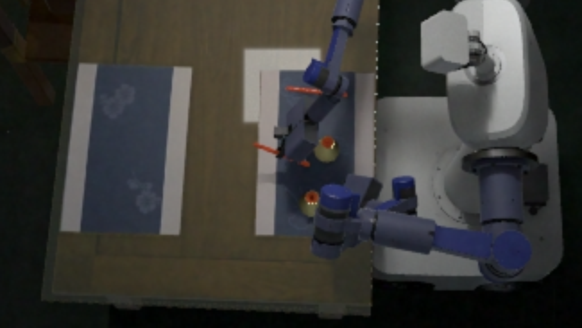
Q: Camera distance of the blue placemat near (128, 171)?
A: 3.06 m
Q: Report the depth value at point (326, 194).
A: 2.36 m
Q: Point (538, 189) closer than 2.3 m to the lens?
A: no
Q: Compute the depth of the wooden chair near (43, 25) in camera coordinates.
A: 3.49 m
